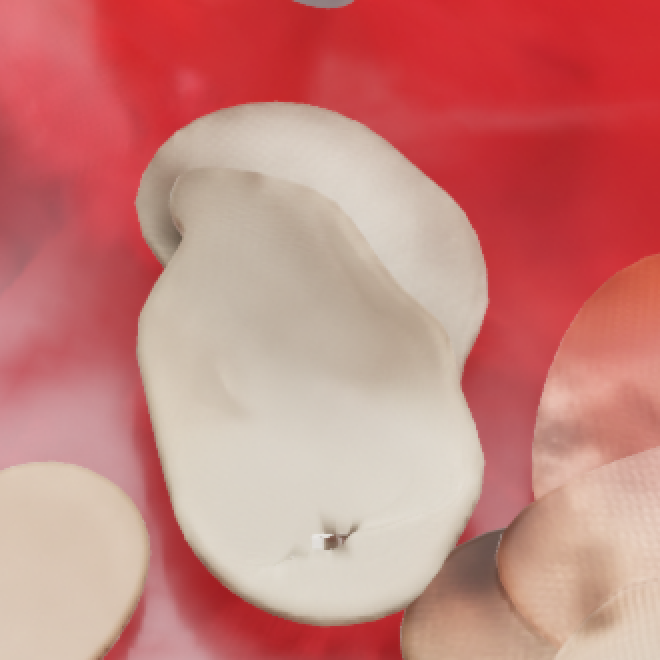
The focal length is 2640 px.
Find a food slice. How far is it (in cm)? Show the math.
Pixel: (347, 401)
Endpoints: (152, 429), (451, 349)
Apparent span = sqrt((451 - 152)^2 + (429 - 349)^2) = 310 px
Real span ≈ 4.1 cm
Depth = focal length * real span / apparent span = 2640 * 4.1 / 310 = 34.9 cm
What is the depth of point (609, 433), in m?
0.337
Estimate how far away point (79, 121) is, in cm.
38.2
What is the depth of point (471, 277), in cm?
35.5
